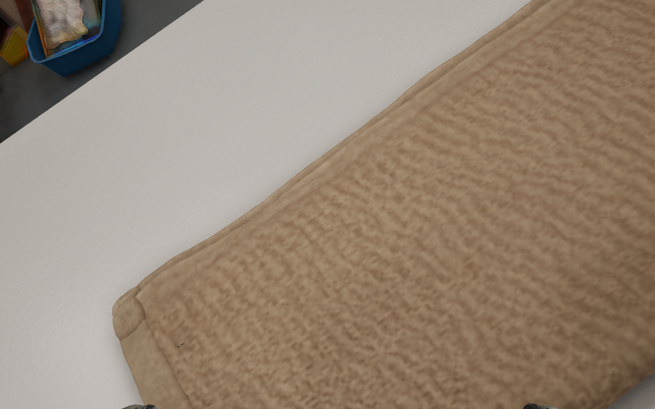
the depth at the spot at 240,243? It's about 29.9 centimeters away.
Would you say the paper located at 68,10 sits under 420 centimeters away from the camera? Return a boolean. true
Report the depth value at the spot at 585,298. 23.8 centimeters.
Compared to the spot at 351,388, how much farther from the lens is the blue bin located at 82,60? 155.3 centimeters.
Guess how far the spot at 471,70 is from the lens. The spot at 471,70 sits about 30.7 centimeters away.
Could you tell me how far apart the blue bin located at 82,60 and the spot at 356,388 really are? About 176.7 centimeters.
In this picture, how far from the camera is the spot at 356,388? Close to 25.4 centimeters.
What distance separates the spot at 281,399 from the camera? Close to 25.8 centimeters.
